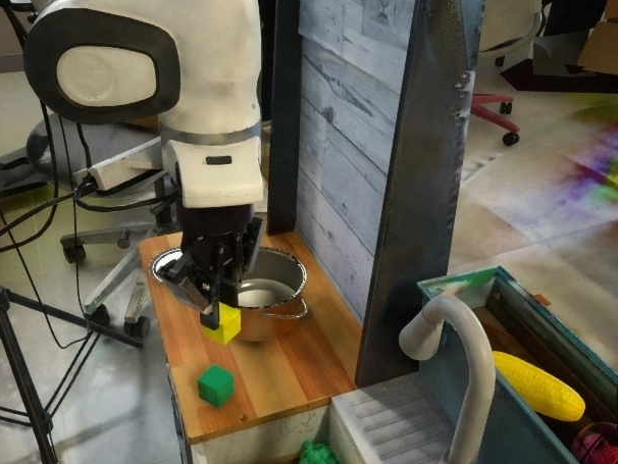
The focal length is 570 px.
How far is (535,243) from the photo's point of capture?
1979mm

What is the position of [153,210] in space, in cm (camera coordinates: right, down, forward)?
(-12.9, -1.8, 47.6)

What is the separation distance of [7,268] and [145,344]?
58.9 centimetres

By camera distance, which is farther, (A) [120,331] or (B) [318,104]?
(A) [120,331]

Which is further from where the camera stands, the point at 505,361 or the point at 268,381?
the point at 268,381

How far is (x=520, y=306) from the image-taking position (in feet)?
1.85

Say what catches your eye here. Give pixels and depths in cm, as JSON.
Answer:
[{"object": "green toy block", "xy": [216, 388], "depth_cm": 62.8}, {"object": "yellow block", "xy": [228, 322], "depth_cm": 60.6}, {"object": "grey faucet spout", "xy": [472, 423], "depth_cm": 46.3}]

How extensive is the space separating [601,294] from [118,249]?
152.4cm

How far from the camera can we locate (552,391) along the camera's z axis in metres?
0.47

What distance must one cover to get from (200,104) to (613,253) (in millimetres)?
1865

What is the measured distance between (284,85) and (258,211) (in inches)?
42.78

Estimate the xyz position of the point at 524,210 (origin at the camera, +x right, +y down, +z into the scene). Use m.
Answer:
(0.811, -0.081, 2.162)

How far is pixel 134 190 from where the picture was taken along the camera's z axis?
1269 millimetres

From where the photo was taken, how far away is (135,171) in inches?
20.76

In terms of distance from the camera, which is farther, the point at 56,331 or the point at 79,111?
the point at 56,331

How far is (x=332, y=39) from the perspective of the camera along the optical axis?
0.68 m

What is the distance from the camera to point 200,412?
63.6cm

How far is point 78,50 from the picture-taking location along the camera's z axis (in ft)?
1.31
